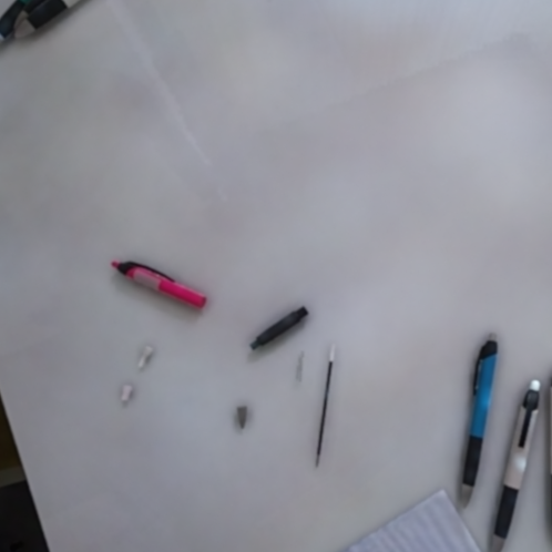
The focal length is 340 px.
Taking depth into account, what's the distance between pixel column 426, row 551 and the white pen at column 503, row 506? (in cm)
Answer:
6.8 cm
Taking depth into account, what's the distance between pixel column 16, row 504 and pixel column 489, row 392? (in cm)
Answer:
85.8 cm
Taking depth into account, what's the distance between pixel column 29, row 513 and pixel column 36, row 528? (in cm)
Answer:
3.0 cm
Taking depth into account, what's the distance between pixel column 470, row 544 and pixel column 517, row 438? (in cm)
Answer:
8.8 cm
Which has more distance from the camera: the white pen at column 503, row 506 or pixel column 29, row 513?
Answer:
pixel column 29, row 513
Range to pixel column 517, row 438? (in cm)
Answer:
19.9 cm
